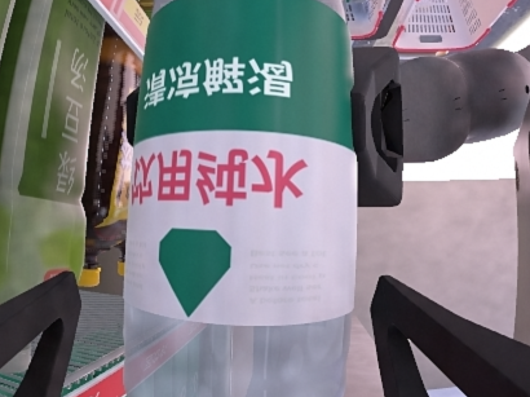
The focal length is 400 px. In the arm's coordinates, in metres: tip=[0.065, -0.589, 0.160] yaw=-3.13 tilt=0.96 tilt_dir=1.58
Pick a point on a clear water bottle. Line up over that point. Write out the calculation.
Clear water bottle: at (241, 21)
Where the gripper would land: (231, 49)
Error right in the image ≈ 0.002 m
Error up in the image ≈ 0.036 m
Image right, in the arm's axes = (cos(yaw), sin(yaw)) = (cos(-3.13), sin(-3.13)) = (-1.000, -0.012)
Image up, in the arm's axes = (-sin(yaw), cos(yaw)) = (0.012, -1.000)
Move = error right × image right + error up × image up = 0.002 × (-1.000, -0.012) + 0.036 × (0.012, -1.000) = (-0.002, -0.036) m
Goal = tip + move = (0.065, -0.589) + (-0.002, -0.036) = (0.063, -0.625) m
Length of the move = √((-0.002)² + (-0.036)²) = 0.036 m
Lined up before moving (within 0.02 m)? 0.036 ≥ 0.02, so no
